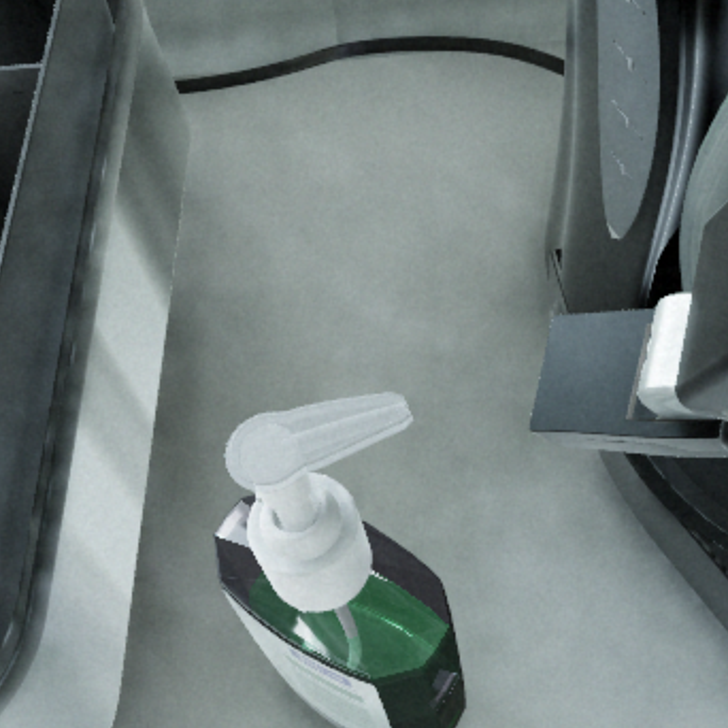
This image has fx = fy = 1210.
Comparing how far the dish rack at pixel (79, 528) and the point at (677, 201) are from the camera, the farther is the point at (677, 201).
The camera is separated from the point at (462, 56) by 56 centimeters.
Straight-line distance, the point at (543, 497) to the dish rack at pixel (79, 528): 18 centimeters.
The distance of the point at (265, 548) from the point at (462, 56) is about 33 centimeters.
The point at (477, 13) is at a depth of 56 centimeters.
